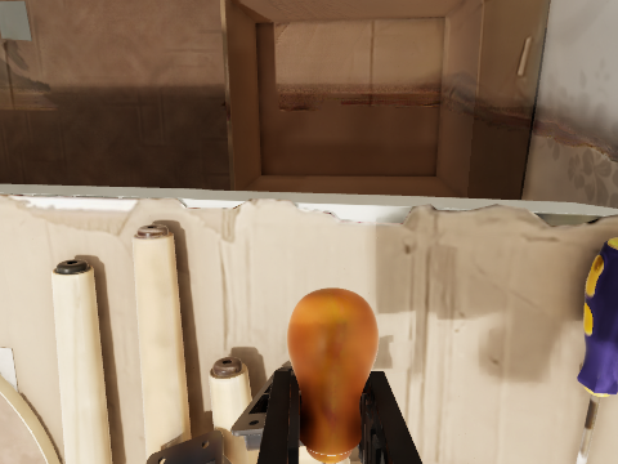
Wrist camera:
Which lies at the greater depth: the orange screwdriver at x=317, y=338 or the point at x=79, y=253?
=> Probably the point at x=79, y=253.
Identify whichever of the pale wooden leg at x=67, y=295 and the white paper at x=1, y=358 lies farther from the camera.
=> The white paper sits farther back.
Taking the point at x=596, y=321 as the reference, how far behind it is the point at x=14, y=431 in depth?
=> Roughly 91 mm farther from the camera.
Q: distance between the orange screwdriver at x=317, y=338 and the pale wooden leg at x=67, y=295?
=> Around 203 mm.
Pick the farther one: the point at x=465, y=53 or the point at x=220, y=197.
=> The point at x=465, y=53, it's more distant.
